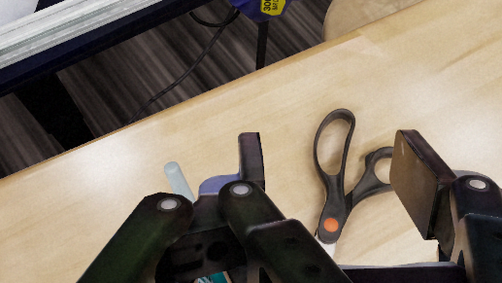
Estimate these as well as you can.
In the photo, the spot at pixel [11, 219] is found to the left of the gripper.
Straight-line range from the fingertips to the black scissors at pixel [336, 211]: 8 inches.
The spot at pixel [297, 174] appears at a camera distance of 15 inches.
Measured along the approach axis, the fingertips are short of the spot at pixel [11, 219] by 6 inches.
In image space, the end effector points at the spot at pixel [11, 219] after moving down.
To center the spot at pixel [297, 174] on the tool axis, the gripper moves 1 inch to the right and 4 inches down.
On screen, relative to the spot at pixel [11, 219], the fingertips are higher.
